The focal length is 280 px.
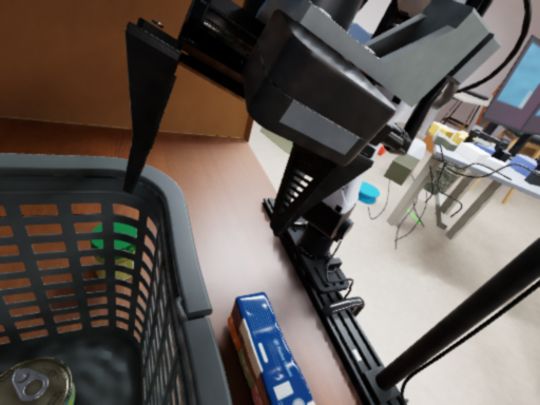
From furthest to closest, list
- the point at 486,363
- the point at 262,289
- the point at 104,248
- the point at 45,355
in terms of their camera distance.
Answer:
the point at 486,363, the point at 262,289, the point at 45,355, the point at 104,248

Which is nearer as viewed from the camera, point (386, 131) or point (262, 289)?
point (386, 131)

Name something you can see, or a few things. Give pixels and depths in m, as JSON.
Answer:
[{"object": "black cable", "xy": [402, 396], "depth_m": 0.400}, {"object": "grey plastic basket", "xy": [111, 353], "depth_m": 0.356}]

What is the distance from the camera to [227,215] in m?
0.660

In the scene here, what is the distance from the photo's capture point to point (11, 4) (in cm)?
60.1

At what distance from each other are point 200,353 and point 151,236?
0.148 meters

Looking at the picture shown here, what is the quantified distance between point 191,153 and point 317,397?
26.87 inches

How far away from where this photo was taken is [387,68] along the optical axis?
8.4 cm

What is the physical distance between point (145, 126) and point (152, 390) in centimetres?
26.4

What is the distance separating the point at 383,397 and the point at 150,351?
0.334 meters

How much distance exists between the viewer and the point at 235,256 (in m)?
0.569

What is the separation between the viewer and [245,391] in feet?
1.265

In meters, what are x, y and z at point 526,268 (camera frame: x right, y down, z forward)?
(0.238, 0.061, 0.257)

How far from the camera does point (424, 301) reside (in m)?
1.646

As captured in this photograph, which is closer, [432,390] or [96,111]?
[96,111]

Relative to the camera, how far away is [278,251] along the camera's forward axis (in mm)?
613

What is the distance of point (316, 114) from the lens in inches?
3.07

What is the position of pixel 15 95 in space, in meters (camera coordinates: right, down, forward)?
(-0.648, -0.272, 0.705)
